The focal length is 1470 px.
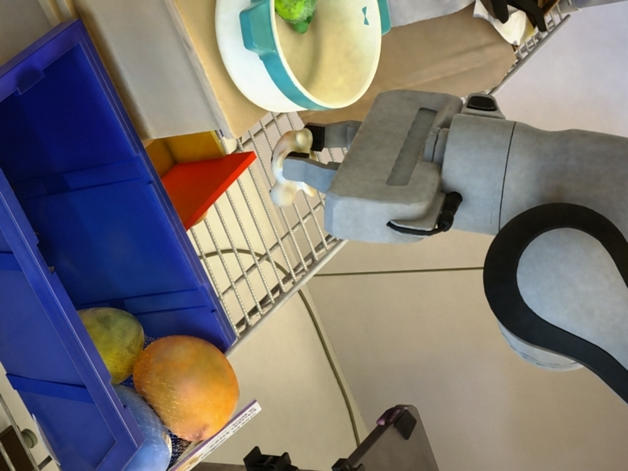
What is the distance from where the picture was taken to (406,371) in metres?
2.554

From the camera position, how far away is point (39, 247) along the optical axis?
118.6 centimetres

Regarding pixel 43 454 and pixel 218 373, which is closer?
pixel 218 373

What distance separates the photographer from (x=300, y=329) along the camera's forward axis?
2557mm

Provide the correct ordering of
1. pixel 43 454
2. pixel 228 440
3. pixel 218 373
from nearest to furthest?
1. pixel 218 373
2. pixel 43 454
3. pixel 228 440

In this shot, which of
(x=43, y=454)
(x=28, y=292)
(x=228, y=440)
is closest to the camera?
(x=28, y=292)

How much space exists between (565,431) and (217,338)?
1369 mm

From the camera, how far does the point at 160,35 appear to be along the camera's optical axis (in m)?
1.043

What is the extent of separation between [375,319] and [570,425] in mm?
375

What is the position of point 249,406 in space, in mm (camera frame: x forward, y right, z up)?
(1164, -51, -136)

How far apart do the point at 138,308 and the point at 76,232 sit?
79 millimetres

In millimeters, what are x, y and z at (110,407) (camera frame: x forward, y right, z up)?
(1064, -147, -125)

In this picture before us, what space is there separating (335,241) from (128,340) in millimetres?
396

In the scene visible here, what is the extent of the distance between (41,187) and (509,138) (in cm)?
36.8

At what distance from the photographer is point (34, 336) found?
1.085 metres

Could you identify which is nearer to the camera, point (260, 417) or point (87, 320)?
point (87, 320)

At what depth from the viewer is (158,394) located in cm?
113.4

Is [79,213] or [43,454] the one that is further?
[43,454]

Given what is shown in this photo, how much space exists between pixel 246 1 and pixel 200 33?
0.041 metres

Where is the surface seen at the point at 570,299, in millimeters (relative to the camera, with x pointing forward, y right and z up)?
(961, 167, -41)

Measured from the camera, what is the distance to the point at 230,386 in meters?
1.144

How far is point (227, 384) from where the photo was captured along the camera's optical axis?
1142 millimetres

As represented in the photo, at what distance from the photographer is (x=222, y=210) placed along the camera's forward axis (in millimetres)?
2419
